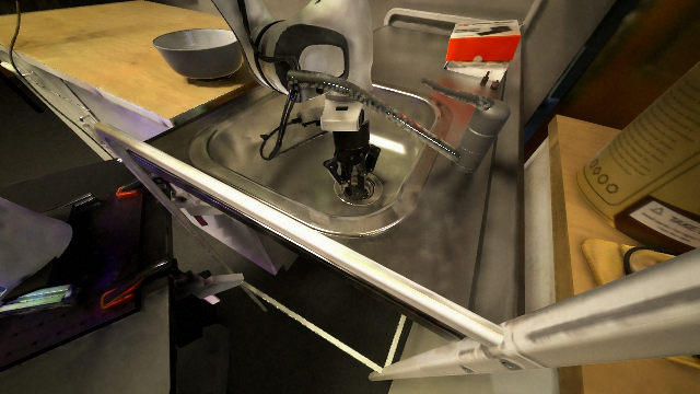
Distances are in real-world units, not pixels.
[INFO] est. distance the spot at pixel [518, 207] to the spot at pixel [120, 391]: 53 cm
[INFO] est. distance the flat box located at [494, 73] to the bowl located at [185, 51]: 74 cm
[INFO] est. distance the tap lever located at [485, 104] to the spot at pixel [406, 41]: 74 cm
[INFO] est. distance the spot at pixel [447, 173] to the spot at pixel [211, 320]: 107 cm
